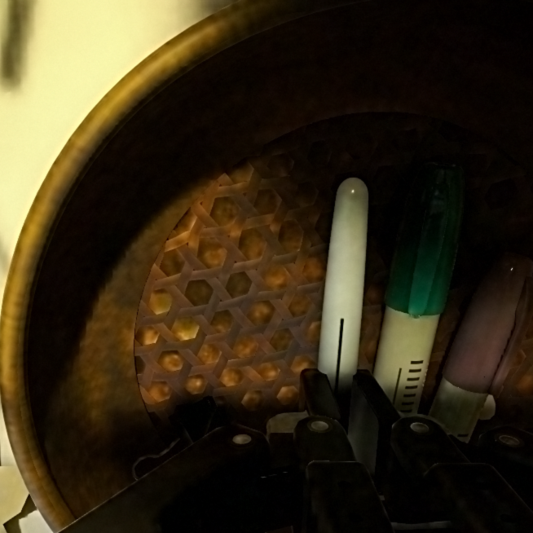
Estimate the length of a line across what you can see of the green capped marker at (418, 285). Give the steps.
Physical size ≈ 2.1 cm
Edges: (387, 279), (448, 292)
Size in pixels = sqrt((448 - 387)^2 + (292 - 279)^2) = 62 px
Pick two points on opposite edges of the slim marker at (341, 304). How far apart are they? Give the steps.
Physical size ≈ 1.1 cm
Edges: (322, 303), (362, 307)
Size in pixels = sqrt((362 - 322)^2 + (307 - 303)^2) = 40 px
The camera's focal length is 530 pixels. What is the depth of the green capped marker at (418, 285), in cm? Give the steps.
Depth = focal length * physical size / size in pixels = 530 * 2.1 / 62 = 18.0 cm
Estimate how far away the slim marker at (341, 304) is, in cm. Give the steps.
Depth = focal length * physical size / size in pixels = 530 * 1.1 / 40 = 14.6 cm
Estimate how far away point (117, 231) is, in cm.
18.4
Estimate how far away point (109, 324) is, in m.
0.200
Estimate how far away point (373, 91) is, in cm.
17.4
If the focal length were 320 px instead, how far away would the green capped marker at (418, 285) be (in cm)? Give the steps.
Depth = focal length * physical size / size in pixels = 320 * 2.1 / 62 = 10.8 cm
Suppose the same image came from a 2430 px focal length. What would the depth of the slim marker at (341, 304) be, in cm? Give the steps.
Depth = focal length * physical size / size in pixels = 2430 * 1.1 / 40 = 66.8 cm
